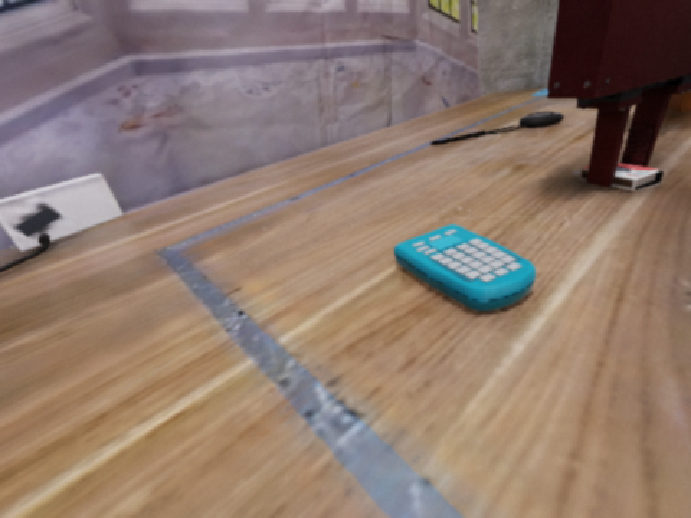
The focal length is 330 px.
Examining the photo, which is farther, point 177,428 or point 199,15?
point 199,15

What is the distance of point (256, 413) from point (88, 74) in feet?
2.016

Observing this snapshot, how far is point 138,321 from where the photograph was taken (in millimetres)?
256

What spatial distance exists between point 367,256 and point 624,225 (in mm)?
207

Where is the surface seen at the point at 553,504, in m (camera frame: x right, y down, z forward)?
(0.072, 0.085, 0.114)

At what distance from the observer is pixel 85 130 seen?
0.523 m

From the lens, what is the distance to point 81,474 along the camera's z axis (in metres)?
0.150

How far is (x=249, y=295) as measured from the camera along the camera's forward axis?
263mm

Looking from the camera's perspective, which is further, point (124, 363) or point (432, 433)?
point (124, 363)

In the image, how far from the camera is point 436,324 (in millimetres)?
200

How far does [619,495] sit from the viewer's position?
0.113 meters

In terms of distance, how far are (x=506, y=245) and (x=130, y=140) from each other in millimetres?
622

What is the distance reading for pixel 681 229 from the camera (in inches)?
9.73

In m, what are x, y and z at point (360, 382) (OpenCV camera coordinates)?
(0.008, 0.065, 0.171)

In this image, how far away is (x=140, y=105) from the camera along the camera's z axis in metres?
0.561

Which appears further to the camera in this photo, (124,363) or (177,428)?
(124,363)

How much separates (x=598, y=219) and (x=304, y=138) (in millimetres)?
628
